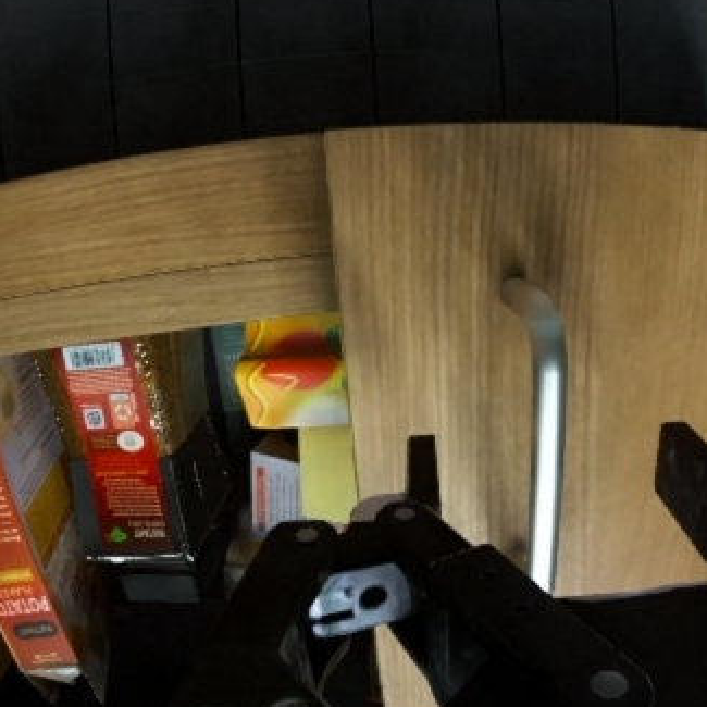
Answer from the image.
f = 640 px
- am i left of the spot at (x=397, y=451)
(Y/N)
= N
- The spot at (x=397, y=451): still ahead of the fingertips after they advance 5.1 cm in the direction they face? (Y/N)
= N
